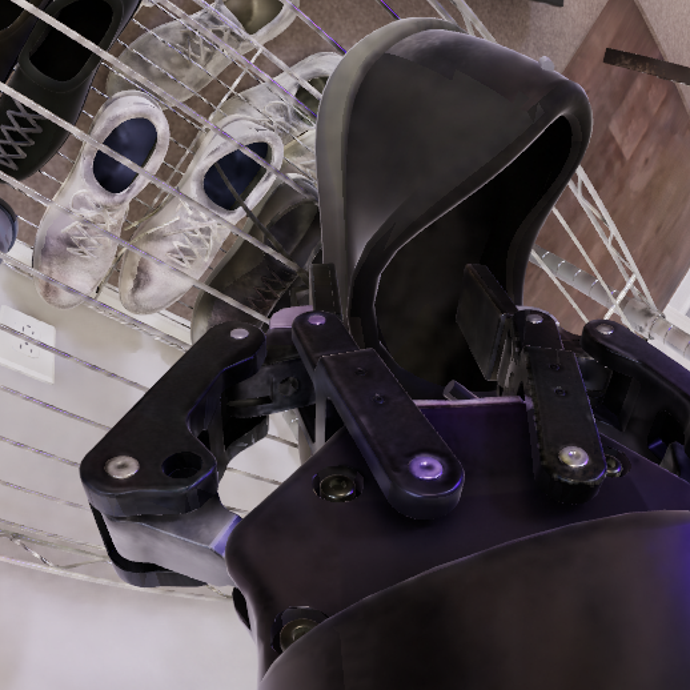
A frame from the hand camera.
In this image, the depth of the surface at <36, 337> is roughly 0.527 meters.
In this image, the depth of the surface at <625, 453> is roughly 0.090 meters.
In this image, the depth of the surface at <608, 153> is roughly 1.168 meters.
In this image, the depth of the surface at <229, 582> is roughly 0.080 meters.
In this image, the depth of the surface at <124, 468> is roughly 0.079 meters.
